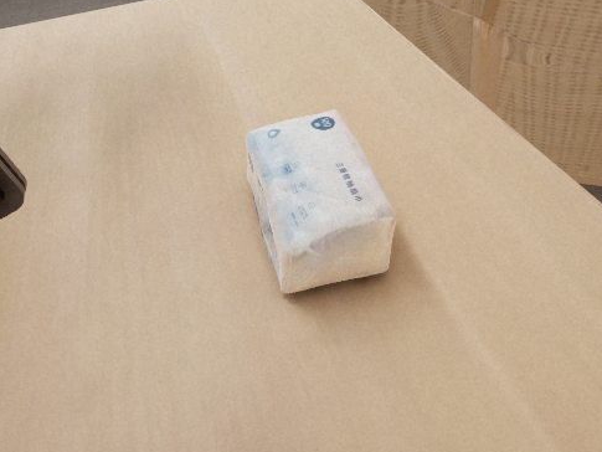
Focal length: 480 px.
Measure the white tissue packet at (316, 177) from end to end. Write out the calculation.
Physical span: about 14.9 cm
Endpoints: (301, 116), (343, 280)
Apparent span = sqrt((343 - 301)^2 + (280 - 116)^2) = 169 px
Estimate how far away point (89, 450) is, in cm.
30.1
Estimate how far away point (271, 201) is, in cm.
36.6
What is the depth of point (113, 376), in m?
0.337
